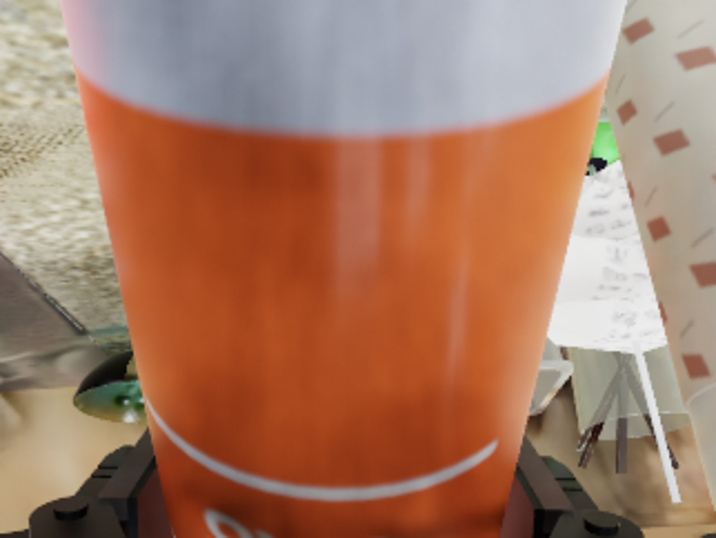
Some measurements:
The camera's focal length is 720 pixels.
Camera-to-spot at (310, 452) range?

86 millimeters.

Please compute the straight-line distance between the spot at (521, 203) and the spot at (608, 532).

58 millimeters.

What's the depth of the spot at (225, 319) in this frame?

77 millimeters.

